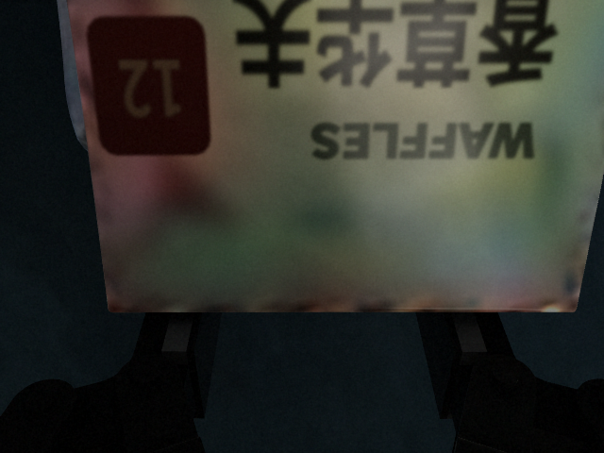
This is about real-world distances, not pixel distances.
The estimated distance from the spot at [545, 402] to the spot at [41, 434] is 9 cm.
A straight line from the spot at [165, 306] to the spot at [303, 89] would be 5 cm long.
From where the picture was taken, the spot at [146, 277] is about 12 cm away.
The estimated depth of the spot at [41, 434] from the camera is 11 cm.
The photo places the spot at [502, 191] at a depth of 12 cm.
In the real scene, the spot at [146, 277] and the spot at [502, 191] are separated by 7 cm, point to point.
